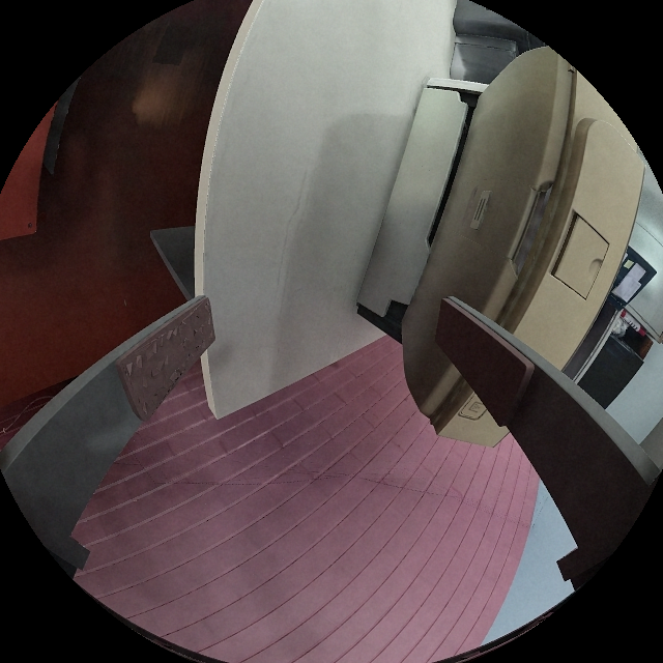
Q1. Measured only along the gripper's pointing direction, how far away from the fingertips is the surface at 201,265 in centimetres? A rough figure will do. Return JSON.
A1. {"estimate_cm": 9}

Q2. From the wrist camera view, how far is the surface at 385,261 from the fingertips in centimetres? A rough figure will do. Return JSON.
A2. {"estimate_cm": 24}

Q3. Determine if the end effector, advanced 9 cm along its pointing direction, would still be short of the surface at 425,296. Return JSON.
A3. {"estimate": true}

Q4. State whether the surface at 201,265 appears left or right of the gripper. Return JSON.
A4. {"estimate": "left"}

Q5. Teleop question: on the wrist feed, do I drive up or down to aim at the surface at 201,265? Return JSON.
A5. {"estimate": "up"}

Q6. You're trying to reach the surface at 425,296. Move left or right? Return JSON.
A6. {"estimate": "right"}

